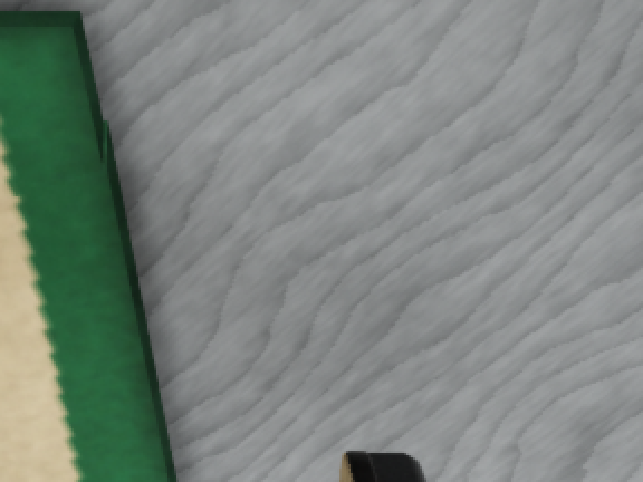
The spot at pixel (371, 248) — depth?
roughly 25.1 cm

Estimate how far from the lens the spot at pixel (286, 244) is.
roughly 24.9 cm

At what distance from the camera does the spot at pixel (83, 253) appear?
roughly 24.0 cm

Q: distance between the spot at pixel (32, 47) and the spot at pixel (311, 309)?
roughly 6.4 cm

Estimate depth: the spot at pixel (32, 47).
roughly 21.9 cm

Using depth, how far is the spot at pixel (10, 186) from the spot at pixel (83, 253)?
roughly 1.6 cm

I'd like the distance from the camera to the spot at pixel (10, 186).
roughly 23.2 cm

Could you estimate how far the spot at pixel (420, 402) is from the camera?
roughly 27.1 cm

